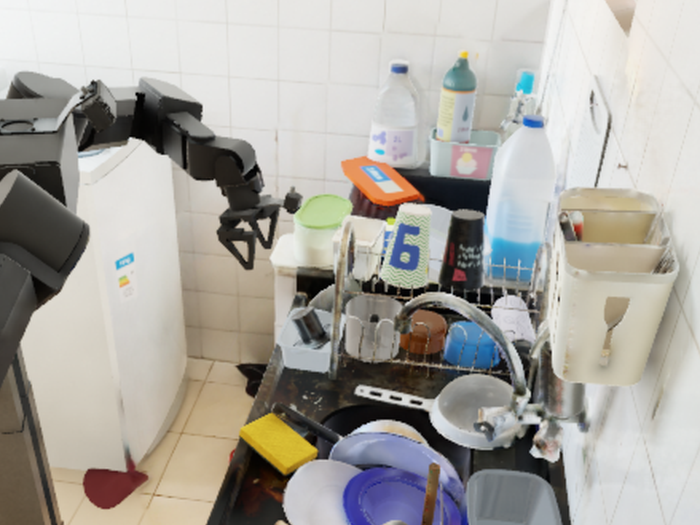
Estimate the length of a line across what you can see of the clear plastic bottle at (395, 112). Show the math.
Real span ≈ 12.7 cm
Endpoints: (373, 112), (417, 113)
Span in the image = √((417 − 373)² + (113 − 112)²) = 44 px
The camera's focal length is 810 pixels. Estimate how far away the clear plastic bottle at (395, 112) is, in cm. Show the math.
Depth = focal length × real span / span in the image = 810 × 12.7 / 44 = 233.8 cm
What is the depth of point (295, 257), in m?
1.805
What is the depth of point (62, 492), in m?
2.467
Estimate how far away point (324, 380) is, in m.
1.561
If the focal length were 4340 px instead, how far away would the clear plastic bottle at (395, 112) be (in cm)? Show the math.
Depth = focal length × real span / span in the image = 4340 × 12.7 / 44 = 1252.7 cm
